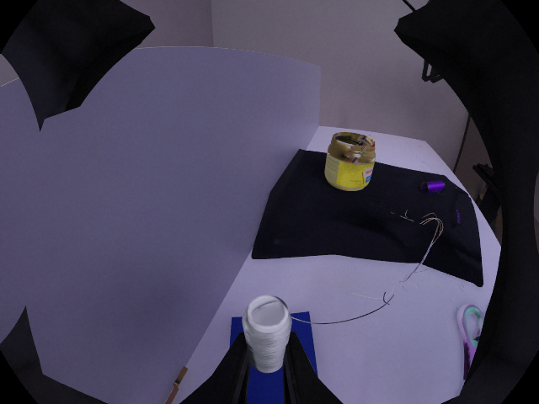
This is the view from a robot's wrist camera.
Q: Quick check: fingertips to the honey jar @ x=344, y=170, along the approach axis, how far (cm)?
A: 21.8
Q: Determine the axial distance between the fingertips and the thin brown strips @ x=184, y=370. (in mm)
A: 7
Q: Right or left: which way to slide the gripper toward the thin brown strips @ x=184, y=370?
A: left
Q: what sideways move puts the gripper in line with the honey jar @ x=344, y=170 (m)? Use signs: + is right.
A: +0.102
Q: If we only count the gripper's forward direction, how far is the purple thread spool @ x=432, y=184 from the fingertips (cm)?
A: 22.0
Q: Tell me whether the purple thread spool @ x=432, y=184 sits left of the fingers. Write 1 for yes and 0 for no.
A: 0
